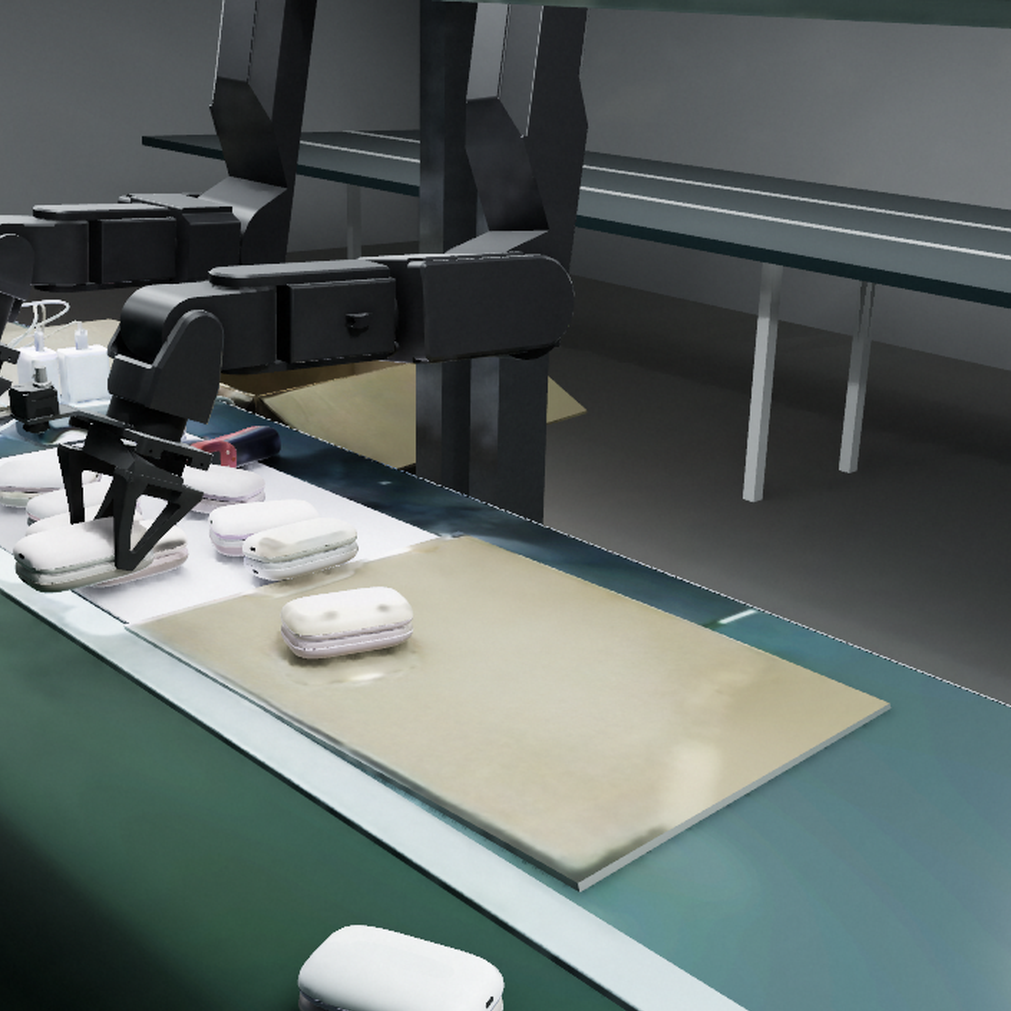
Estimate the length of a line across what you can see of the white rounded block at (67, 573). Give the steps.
Real size ≈ 9.0 cm
Edges: (20, 578), (147, 567)
Size in pixels = sqrt((147 - 20)^2 + (578 - 567)^2) = 127 px
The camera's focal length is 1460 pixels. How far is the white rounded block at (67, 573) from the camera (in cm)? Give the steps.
Depth = focal length * real size / size in pixels = 1460 * 9.0 / 127 = 103.5 cm
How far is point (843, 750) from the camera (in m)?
1.00
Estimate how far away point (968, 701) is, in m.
1.09
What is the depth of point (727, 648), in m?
1.15
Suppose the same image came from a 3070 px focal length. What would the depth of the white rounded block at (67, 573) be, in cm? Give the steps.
Depth = focal length * real size / size in pixels = 3070 * 9.0 / 127 = 217.6 cm
